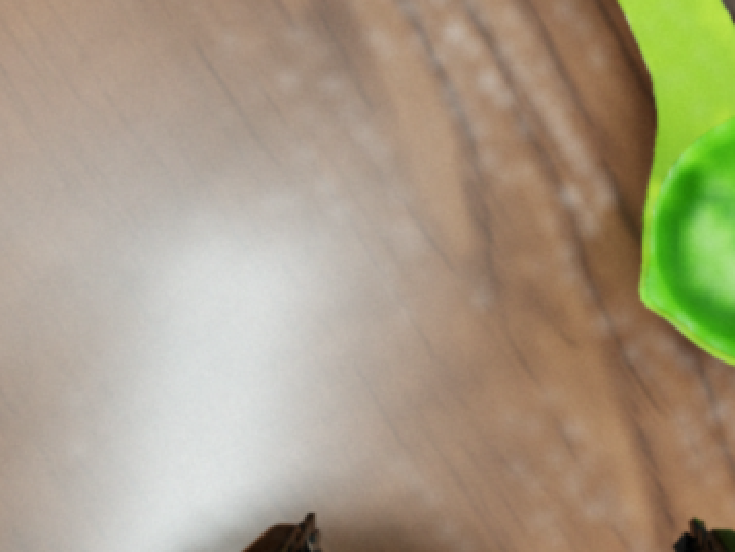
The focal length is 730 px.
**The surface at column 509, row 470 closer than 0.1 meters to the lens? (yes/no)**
no

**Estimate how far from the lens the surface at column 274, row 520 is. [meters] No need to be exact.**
0.17 meters

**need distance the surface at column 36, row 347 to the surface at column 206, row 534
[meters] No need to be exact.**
0.06 meters

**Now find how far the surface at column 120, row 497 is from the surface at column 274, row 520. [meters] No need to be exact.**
0.04 meters

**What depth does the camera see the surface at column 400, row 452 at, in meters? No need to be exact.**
0.16 meters

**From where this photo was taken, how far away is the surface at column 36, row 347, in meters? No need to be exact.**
0.18 meters

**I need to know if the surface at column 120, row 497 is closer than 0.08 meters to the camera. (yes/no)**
no

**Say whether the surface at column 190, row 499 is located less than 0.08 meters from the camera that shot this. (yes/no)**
no

